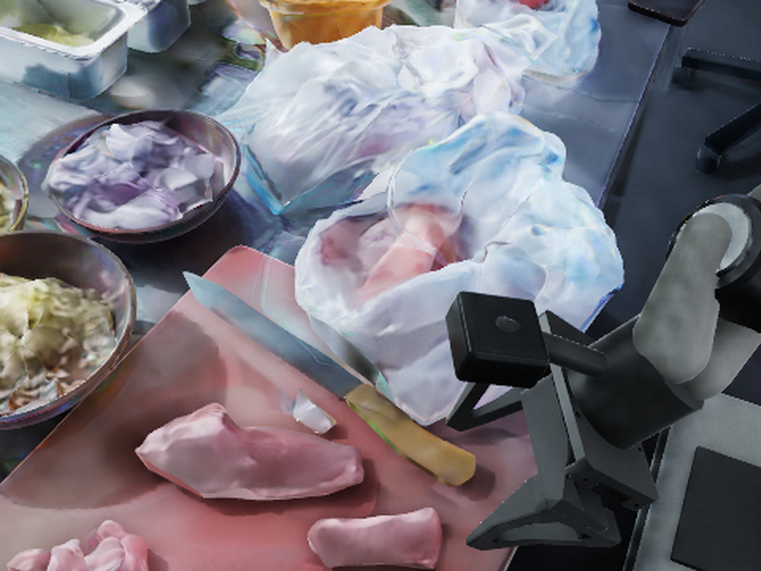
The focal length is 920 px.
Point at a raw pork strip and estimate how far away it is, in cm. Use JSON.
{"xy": [405, 548], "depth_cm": 59.0}
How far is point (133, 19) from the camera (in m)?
0.923
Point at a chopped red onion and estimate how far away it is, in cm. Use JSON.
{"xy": [145, 157], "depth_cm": 82.1}
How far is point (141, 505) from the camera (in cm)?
61.1
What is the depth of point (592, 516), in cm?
46.6
